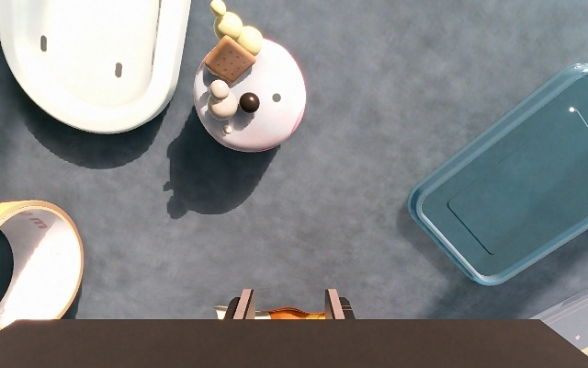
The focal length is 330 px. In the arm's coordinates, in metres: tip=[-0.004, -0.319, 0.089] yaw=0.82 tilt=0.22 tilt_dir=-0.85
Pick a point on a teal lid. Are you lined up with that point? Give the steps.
Teal lid: pixel (534, 156)
Going straight down, the gripper lands at: (292, 254)
Gap right in the image ~ 0.167 m
Gap up in the image ~ 0.085 m
Image right, in the arm's axes = (cos(yaw), sin(yaw)) = (cos(0.82), sin(0.82)) = (0.682, 0.731)
Image up, in the arm's axes = (-sin(yaw), cos(yaw)) = (-0.731, 0.682)
Move = gap right * image right + gap up * image up = 0.167 * (0.682, 0.731) + 0.085 * (-0.731, 0.682) = (0.052, 0.180) m
New position = tip + move = (-0.004, -0.319) + (0.052, 0.180) = (0.048, -0.139) m
Length of the move = sqrt(0.052**2 + 0.180**2) = 0.187 m
Lined up (within 0.02 m)? 0.187 >= 0.02, so no
